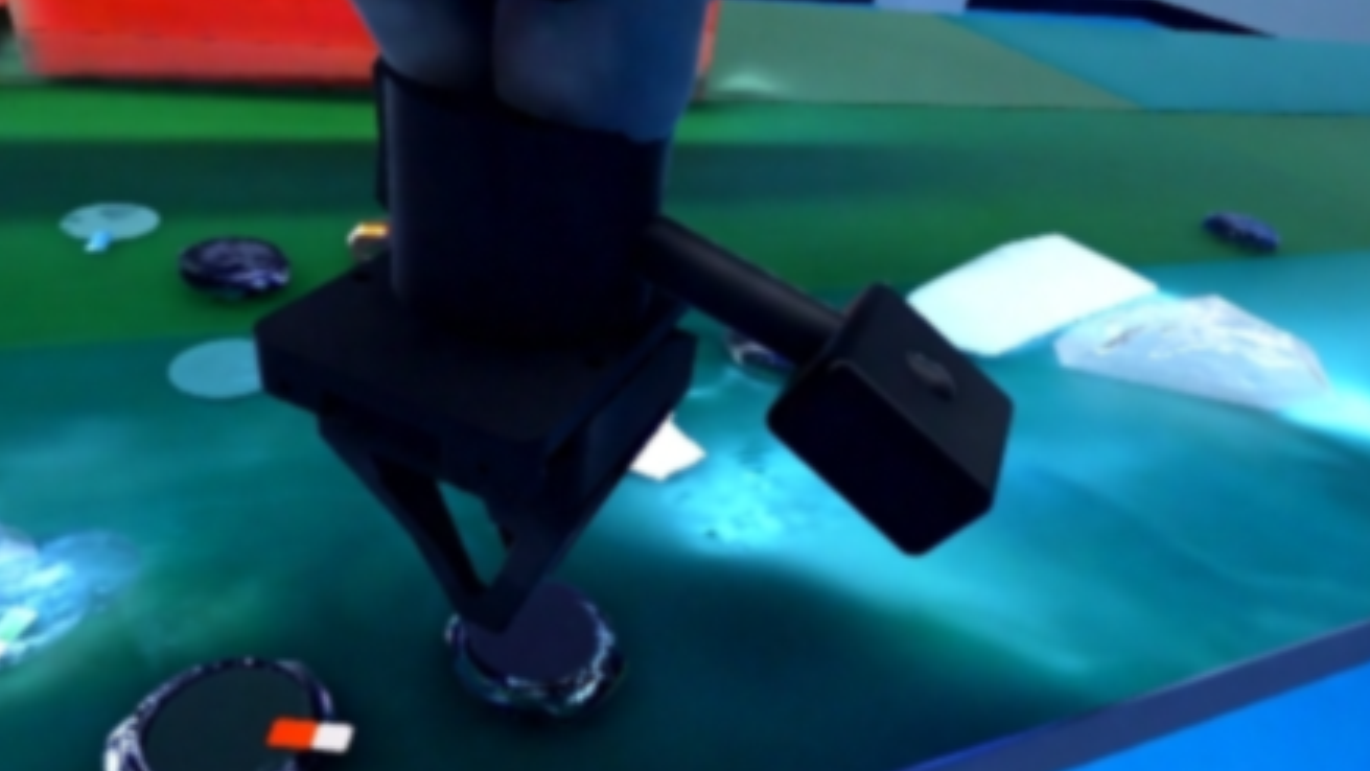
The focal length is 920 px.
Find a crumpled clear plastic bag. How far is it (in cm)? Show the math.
Location: (1214, 346)
Edge pixels: (1088, 321), (1325, 370)
Size in the image = sqrt((1325 - 1088)^2 + (370 - 321)^2) = 242 px
Real size: about 14.0 cm
Distance from the camera = focal length * real size / size in the image = 920 * 14.0 / 242 = 53.2 cm
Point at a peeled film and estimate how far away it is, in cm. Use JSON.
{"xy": [20, 622], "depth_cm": 26.2}
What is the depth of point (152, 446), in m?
0.34
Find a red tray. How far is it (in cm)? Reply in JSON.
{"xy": [167, 61], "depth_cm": 64.2}
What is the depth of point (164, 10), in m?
0.62
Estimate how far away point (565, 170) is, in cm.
16.4
